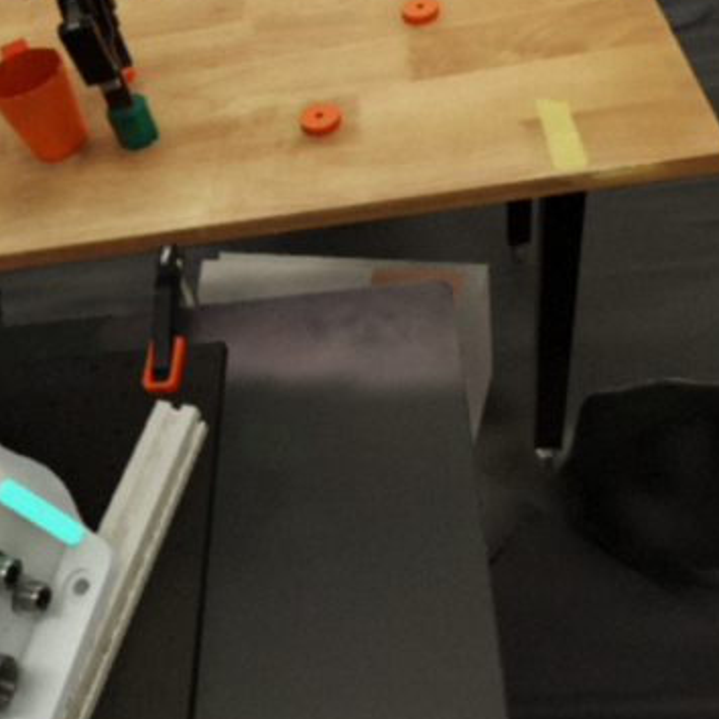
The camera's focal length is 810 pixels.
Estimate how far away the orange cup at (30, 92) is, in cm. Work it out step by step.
True span ~ 10.6 cm
Edge pixels: (12, 55), (64, 159)
Apparent span = sqrt((64 - 12)**2 + (159 - 55)**2) = 116 px
Distance = focal length * true span / apparent span = 810 * 10.6 / 116 = 74.0 cm
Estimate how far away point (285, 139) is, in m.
0.722
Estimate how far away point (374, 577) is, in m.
0.426
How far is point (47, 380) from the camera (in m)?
0.543
